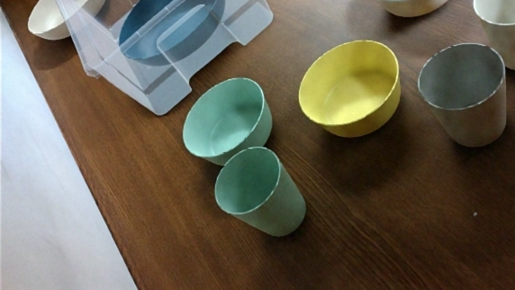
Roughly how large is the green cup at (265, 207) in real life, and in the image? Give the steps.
Actual span ≈ 10.0 cm
Edges: (232, 157), (284, 235)
Span in the image = sqrt((284 - 232)^2 + (235 - 157)^2) = 94 px
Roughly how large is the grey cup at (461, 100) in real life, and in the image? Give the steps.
Actual span ≈ 9.9 cm
Edges: (461, 43), (461, 145)
Span in the image = 145 - 43 = 102 px
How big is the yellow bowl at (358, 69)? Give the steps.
Actual span ≈ 11.9 cm
Edges: (300, 89), (400, 89)
Span in the image = 400 - 300 = 100 px
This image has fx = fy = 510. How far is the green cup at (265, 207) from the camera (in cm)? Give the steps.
Depth = focal length * actual span / span in the image = 510 * 10.0 / 94 = 54.3 cm
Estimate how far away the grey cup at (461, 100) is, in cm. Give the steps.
Depth = focal length * actual span / span in the image = 510 * 9.9 / 102 = 49.5 cm
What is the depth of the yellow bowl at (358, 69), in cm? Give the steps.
Depth = focal length * actual span / span in the image = 510 * 11.9 / 100 = 60.7 cm
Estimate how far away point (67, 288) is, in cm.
47.7
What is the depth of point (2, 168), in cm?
57.1
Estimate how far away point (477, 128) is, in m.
0.465
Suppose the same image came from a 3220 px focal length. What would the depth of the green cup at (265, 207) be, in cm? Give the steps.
Depth = focal length * actual span / span in the image = 3220 * 10.0 / 94 = 342.6 cm
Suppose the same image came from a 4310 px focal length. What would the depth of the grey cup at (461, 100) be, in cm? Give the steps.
Depth = focal length * actual span / span in the image = 4310 * 9.9 / 102 = 418.3 cm
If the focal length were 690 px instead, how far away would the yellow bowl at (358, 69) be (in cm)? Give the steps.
Depth = focal length * actual span / span in the image = 690 * 11.9 / 100 = 82.1 cm
